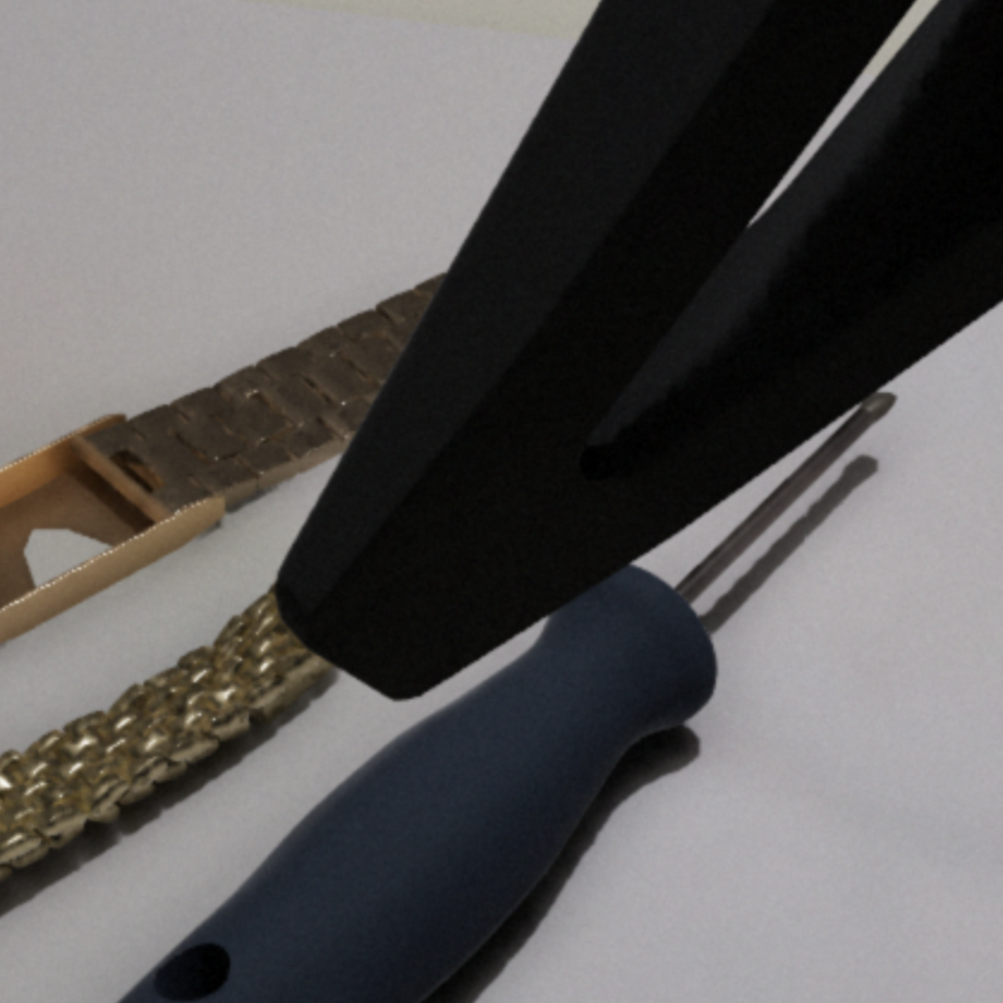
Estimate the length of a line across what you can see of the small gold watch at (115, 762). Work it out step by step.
True size ~ 1.4 cm
Edges: (86, 713), (137, 799)
Size in pixels = sqrt((137 - 86)**2 + (799 - 713)**2) = 100 px
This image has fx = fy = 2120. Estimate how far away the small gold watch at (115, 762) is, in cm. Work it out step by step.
Distance = focal length * true size / size in pixels = 2120 * 1.4 / 100 = 29.7 cm
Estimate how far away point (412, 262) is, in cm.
36.6
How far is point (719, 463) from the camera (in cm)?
11.0
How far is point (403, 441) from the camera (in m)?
0.092
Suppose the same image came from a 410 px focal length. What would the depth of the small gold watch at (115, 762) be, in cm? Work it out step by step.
Distance = focal length * true size / size in pixels = 410 * 1.4 / 100 = 5.7 cm
